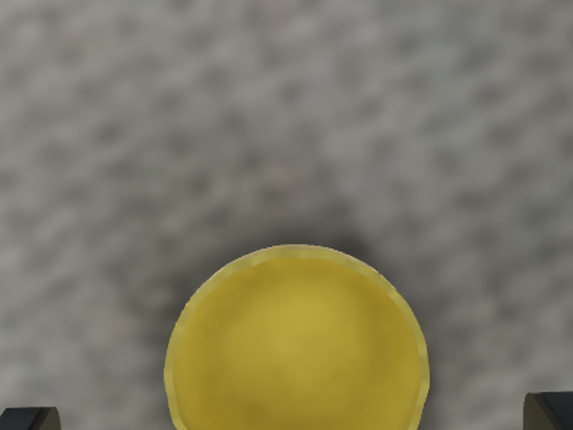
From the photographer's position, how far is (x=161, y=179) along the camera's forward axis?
0.191m

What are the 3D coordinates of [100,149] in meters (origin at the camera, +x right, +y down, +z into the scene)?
(-0.035, -0.012, 0.189)

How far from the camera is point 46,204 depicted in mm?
191

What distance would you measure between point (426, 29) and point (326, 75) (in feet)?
0.067

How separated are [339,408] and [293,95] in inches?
2.42

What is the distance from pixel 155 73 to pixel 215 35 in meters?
0.013

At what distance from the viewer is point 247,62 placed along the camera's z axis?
186mm

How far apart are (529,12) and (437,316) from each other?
2.40 inches

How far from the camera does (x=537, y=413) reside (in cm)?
14.0

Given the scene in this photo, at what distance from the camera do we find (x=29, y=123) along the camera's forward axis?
0.617 ft

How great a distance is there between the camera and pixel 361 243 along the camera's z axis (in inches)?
7.62

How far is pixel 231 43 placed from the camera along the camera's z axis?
18.5 cm

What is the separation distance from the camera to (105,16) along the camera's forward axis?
0.184m

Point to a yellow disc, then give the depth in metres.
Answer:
(294,325), 0.193 metres

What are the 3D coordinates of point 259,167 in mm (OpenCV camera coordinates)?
(-5, -9, 190)
